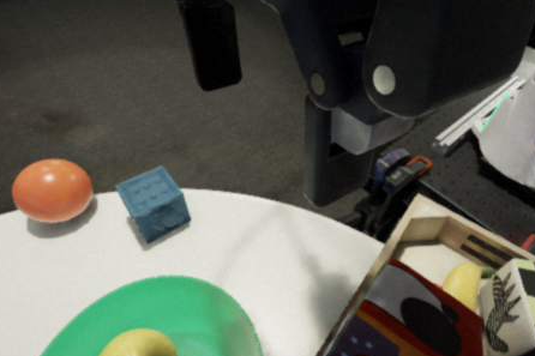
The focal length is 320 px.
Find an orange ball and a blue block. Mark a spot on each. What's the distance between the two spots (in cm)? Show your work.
Orange ball: pixel (41, 199), depth ~ 33.5 cm
Blue block: pixel (161, 203), depth ~ 34.3 cm
Gap across the image ~ 12.1 cm
Depth gap = 34.3 - 33.5 = 0.8 cm
Distance = sqrt(gap across the image**2 + depth gap**2) = sqrt(12.1**2 + 0.8**2) = 12.1 cm
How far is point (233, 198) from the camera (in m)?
0.422
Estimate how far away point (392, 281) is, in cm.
22.2
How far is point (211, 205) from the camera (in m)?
0.411
